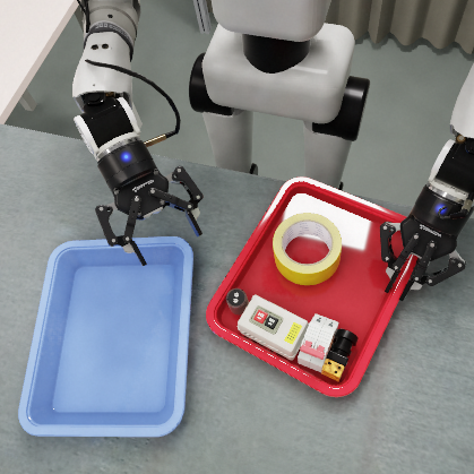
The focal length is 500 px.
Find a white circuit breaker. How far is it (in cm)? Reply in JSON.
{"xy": [310, 347], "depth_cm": 71.4}
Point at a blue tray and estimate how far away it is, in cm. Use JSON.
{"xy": [119, 381], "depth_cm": 79.4}
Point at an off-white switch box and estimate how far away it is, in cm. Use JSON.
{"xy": [273, 334], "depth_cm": 74.5}
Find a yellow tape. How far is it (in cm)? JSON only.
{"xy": [282, 237], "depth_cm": 81.5}
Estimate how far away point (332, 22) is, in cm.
201.8
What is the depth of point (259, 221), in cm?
89.5
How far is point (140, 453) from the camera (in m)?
0.745
